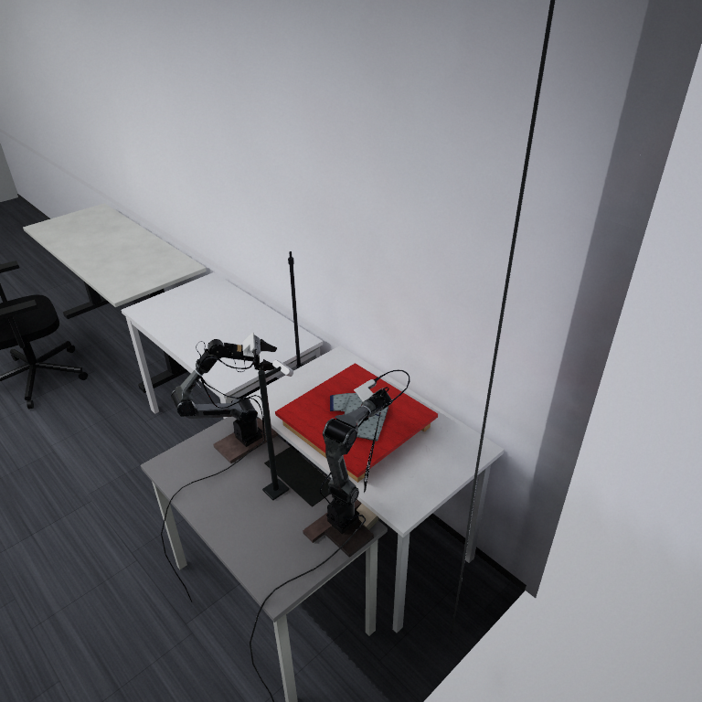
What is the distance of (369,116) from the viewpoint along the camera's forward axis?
228.3 cm

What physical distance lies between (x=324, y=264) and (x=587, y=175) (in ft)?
4.612

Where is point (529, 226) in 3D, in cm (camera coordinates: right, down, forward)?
(57.3, -40.0, 196.3)

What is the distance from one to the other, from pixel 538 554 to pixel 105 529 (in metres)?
2.093

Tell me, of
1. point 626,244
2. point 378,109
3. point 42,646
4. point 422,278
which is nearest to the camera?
point 626,244

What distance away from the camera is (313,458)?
2.462 meters

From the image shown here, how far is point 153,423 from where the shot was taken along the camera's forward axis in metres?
3.709

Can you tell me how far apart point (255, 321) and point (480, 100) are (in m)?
1.752

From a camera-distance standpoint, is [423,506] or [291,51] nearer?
[423,506]

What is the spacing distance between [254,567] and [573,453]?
1207 millimetres

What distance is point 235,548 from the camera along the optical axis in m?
2.169

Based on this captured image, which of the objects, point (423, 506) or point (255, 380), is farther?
point (255, 380)

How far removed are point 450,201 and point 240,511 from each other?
4.506 feet

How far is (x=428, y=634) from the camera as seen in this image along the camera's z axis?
8.617 ft

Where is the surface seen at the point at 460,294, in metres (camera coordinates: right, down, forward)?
(0.414, -0.213, 2.319)

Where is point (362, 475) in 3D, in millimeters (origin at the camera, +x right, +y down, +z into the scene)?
(44, 481, 2359)

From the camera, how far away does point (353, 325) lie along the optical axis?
293.1 centimetres

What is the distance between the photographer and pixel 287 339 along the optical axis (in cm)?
312.6

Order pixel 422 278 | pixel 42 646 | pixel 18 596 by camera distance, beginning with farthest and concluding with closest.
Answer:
pixel 18 596, pixel 42 646, pixel 422 278

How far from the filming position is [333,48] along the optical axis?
227.8cm

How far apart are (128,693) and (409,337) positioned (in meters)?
1.839

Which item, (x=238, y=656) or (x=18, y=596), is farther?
(x=18, y=596)

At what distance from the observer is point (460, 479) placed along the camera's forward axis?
2.365 meters
